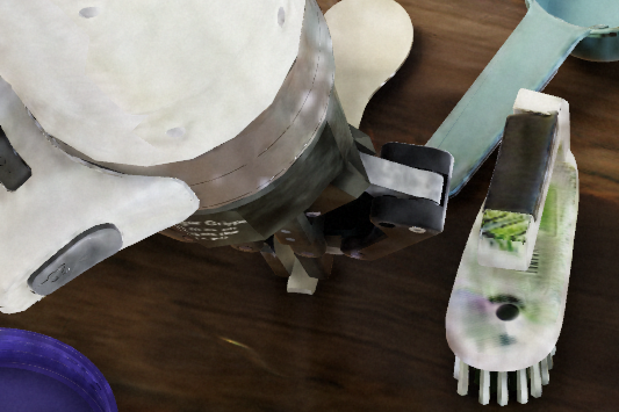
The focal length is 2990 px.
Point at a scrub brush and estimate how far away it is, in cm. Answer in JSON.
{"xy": [504, 338], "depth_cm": 99.8}
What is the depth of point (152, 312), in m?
1.049
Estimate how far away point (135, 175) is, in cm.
84.5
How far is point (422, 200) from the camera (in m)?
0.962
